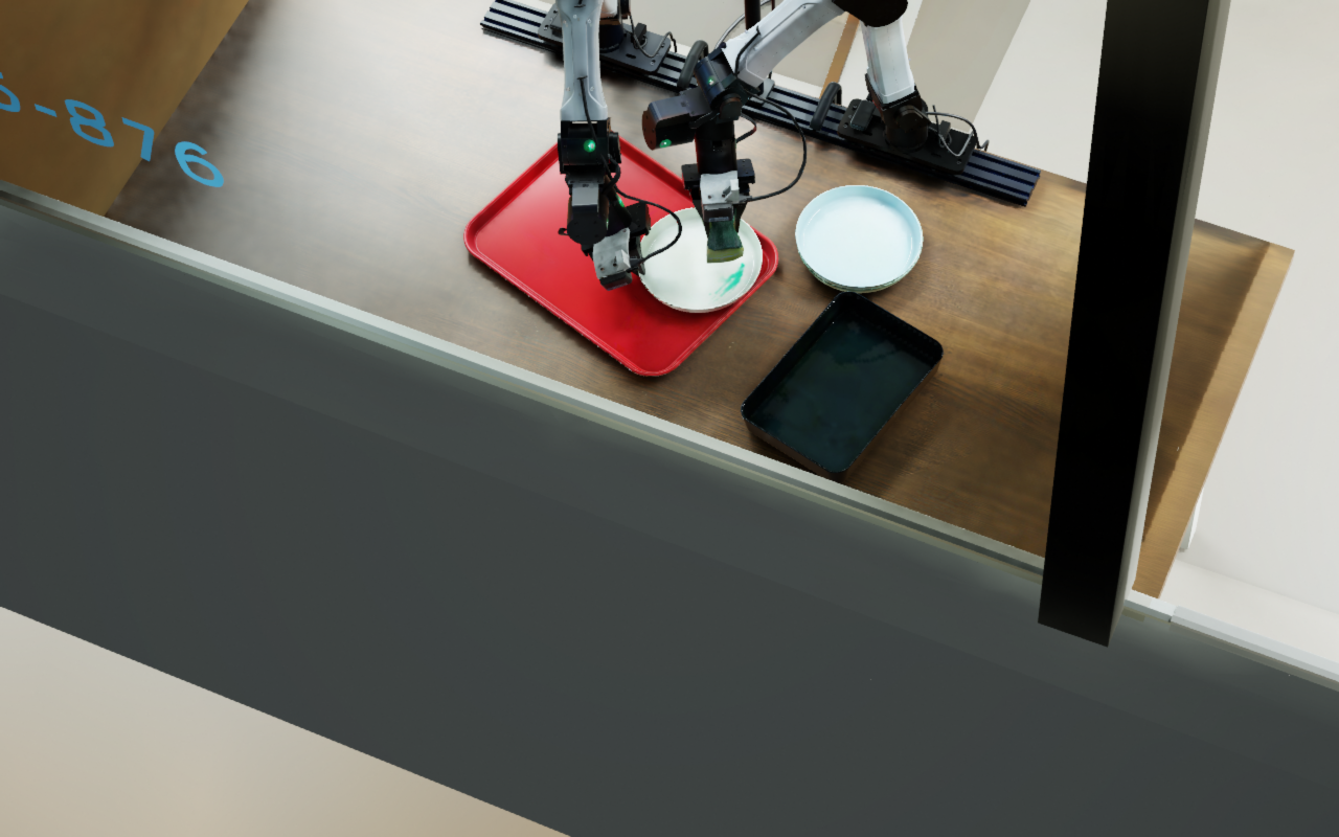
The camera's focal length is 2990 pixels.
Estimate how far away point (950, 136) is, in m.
4.435
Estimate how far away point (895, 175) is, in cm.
445.8
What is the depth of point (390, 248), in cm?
443.4
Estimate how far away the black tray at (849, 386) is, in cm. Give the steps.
Actual size ≈ 18.7 cm
Opposite edges: (794, 344), (891, 426)
Size in the image = √((891 − 794)² + (426 − 344)²) = 127 px
Depth = focal length × actual size / size in the image = 2990 × 18.7 / 127 = 440.3 cm
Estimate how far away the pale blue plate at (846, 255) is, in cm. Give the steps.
Actual size ≈ 18.3 cm
Opposite edges: (796, 237), (921, 237)
Size in the image = 921 − 796 = 125 px
Depth = focal length × actual size / size in the image = 2990 × 18.3 / 125 = 437.7 cm
